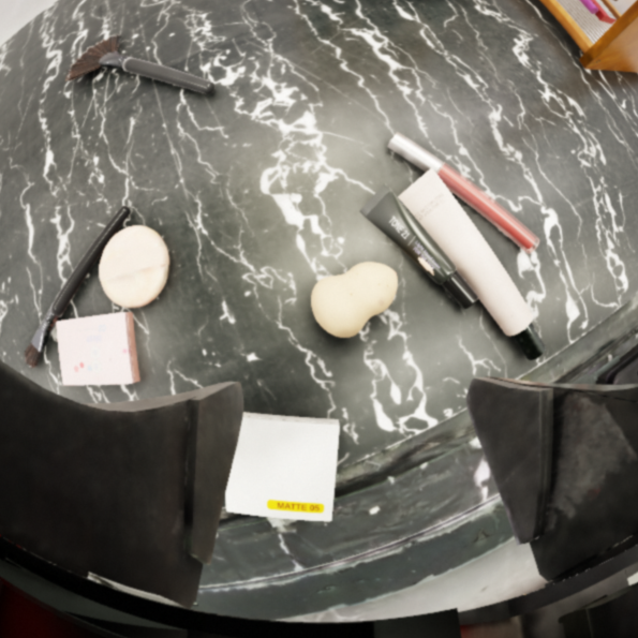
- What is the distance between the camera and the round powder puff at column 143, row 272? No need to be exact.
- Roughly 0.21 m from the viewpoint.
- Tell me the distance between pixel column 169, row 282 and the pink square compact at column 105, row 351. No need to be exact.
- 0.07 m
- i need the depth for the black makeup brush at column 106, row 50
No need to be exact.
- 0.22 m, roughly.
- How far does pixel column 164, row 35 sit from the round powder puff at column 143, row 272? No need to be exact.
- Best guess: 0.25 m.
- In this picture, how far from the camera is the beige makeup sponge at column 356, row 293? No need to be exact.
- 0.19 m or so.
- How far is pixel column 164, row 35 from me, looking through this camera? No need to be exact.
- I'd say 0.22 m.
- Range to the pink cream tube at column 435, row 213? No need to be exact.
- It's 0.21 m away.
- Pixel column 583, row 569 vs the red lip gloss at column 465, row 191, which is nearer the lens?
- Pixel column 583, row 569 is closer to the camera.
